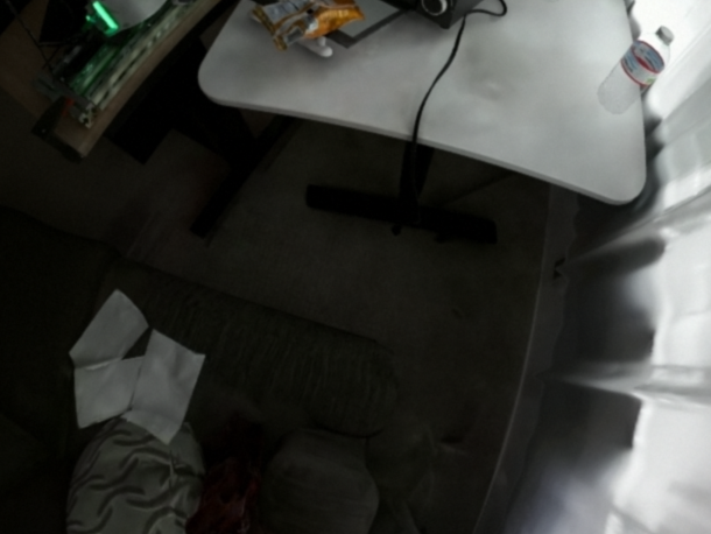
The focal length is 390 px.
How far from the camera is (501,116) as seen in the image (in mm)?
534

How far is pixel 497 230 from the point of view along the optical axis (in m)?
1.261

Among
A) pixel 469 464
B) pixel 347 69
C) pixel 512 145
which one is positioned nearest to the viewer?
pixel 512 145

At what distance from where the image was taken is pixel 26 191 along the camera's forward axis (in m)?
1.410

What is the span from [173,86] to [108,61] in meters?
0.178

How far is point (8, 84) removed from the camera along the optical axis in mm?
631

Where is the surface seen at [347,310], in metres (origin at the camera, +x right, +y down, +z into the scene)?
(-0.024, 0.140, 1.233)

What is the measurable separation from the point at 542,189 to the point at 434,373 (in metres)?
0.766

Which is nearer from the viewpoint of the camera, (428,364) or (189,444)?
(189,444)

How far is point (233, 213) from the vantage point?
4.320 ft

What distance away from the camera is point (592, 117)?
1.738 ft

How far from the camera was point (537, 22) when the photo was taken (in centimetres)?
57.4

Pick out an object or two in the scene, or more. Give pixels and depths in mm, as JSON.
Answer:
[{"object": "paper towel sheet", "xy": [93, 345], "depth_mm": 808}, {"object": "water bottle", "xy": [647, 61], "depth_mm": 387}]

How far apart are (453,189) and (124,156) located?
134.8 centimetres

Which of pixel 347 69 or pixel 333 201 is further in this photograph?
pixel 333 201

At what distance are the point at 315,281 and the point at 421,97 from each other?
808 millimetres

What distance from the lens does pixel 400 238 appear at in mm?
1271

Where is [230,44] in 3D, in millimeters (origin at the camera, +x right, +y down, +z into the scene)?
(-225, -397, 588)
